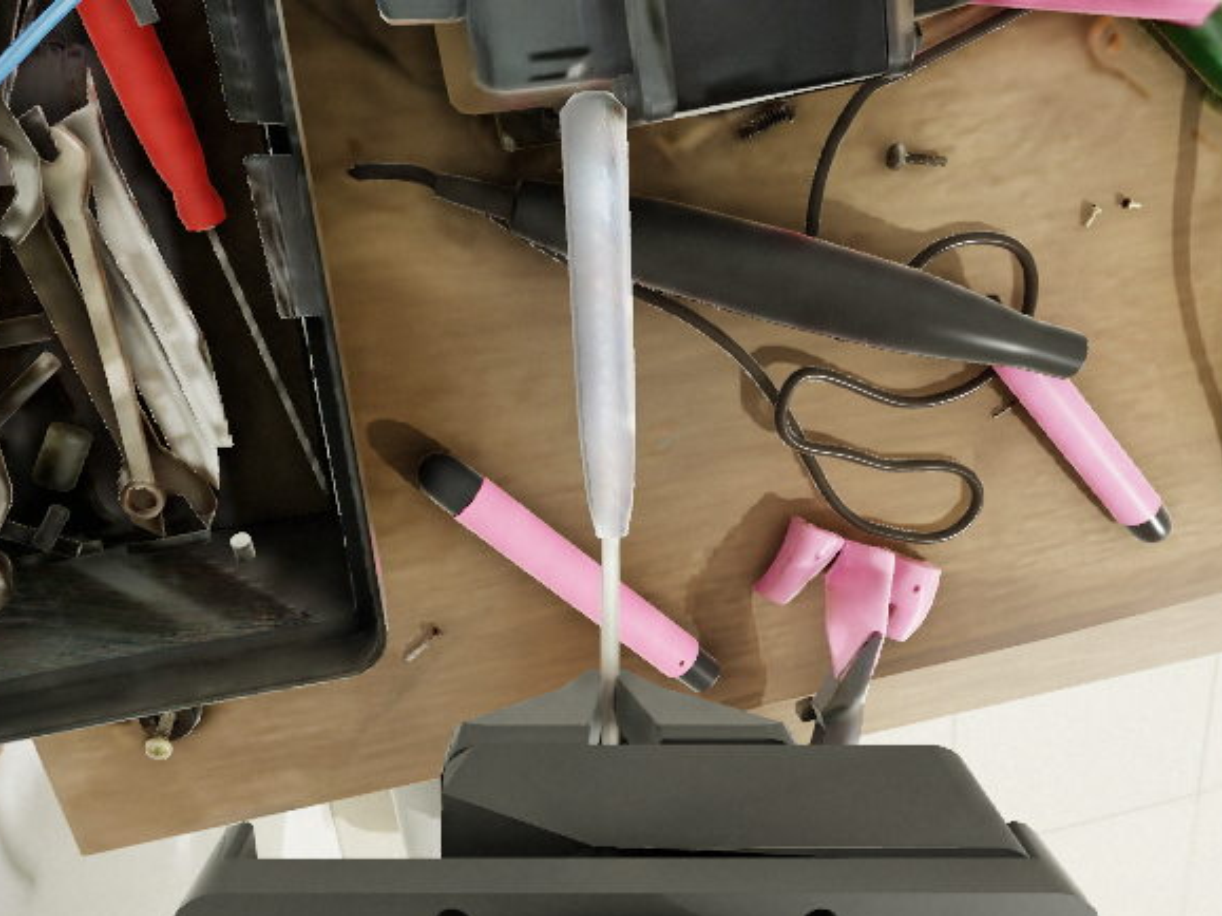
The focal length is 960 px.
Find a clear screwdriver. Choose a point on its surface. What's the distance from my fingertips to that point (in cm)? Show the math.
Where the fingertips would meet: pixel (607, 696), depth ≈ 21.0 cm
Clear screwdriver: pixel (604, 134), depth ≈ 17.6 cm
Ahead = object depth − fingertip depth = 17.6 − 21.0 = -3.4 cm
Right of the fingertips ≈ -0.1 cm
Down from the fingertips ≈ -11.0 cm
Distance = √(ahead² + right² + down²) = √((-3.4)² + (-0.1)² + (-11.0)²) = 11.5 cm
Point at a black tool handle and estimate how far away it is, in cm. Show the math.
Location: (777, 294)
Opposite edges: (842, 339), (863, 253)
Size in the image = √((863 − 842)² + (339 − 253)²) = 89 px
Real size ≈ 3.0 cm
Distance = focal length × real size / size in the image = 960 × 3.0 / 89 = 32.4 cm
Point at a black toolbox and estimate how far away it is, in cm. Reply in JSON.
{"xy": [89, 625], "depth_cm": 29.2}
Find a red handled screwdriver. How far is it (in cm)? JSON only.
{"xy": [178, 153], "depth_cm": 27.2}
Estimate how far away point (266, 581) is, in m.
0.309
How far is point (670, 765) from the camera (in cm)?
12.6
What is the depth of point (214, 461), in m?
0.314
